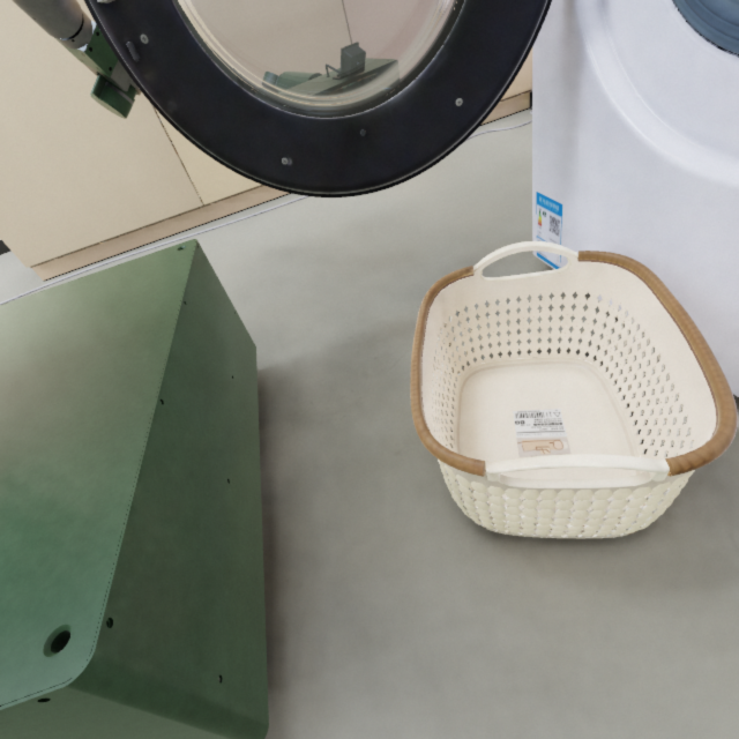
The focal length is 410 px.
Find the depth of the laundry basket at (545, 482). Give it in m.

0.297m

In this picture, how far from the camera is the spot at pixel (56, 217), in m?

1.266m

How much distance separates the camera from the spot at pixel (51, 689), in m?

0.171m

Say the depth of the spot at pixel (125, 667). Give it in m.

0.192m

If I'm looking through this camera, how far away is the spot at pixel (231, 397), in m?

0.469m

